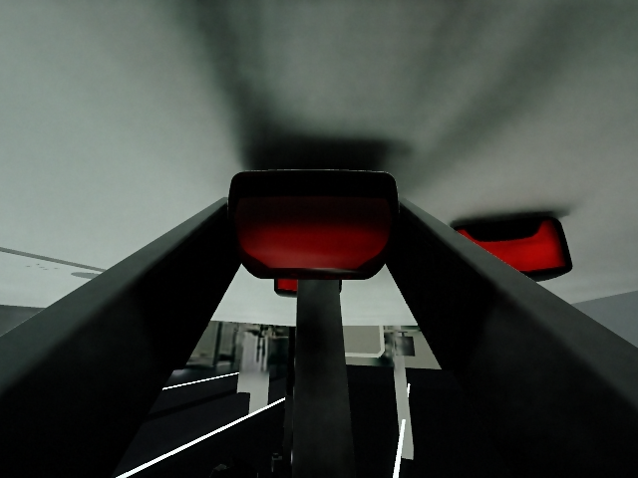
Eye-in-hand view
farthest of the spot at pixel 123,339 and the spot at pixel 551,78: the spot at pixel 551,78
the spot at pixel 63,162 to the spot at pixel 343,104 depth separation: 23 millimeters
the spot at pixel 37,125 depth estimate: 77 millimeters
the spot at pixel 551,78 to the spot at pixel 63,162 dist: 159 millimeters
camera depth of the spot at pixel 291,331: 219 millimeters
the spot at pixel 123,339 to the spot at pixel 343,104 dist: 72 millimeters
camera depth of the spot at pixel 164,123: 77 millimeters
